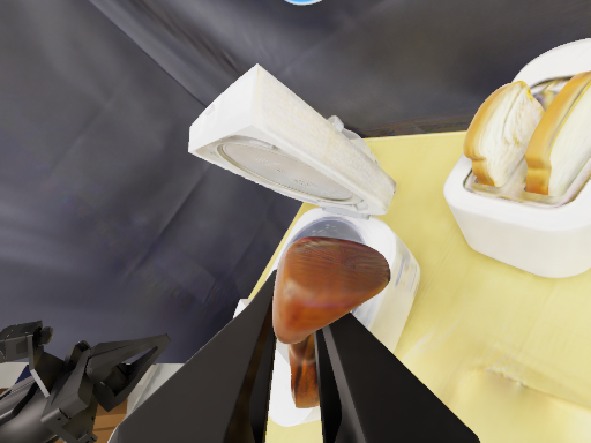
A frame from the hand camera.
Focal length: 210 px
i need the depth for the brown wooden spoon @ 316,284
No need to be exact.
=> about 5 centimetres
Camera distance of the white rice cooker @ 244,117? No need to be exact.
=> about 14 centimetres
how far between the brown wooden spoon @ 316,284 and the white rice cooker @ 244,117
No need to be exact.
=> about 14 centimetres
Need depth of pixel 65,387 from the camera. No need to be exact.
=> about 22 centimetres
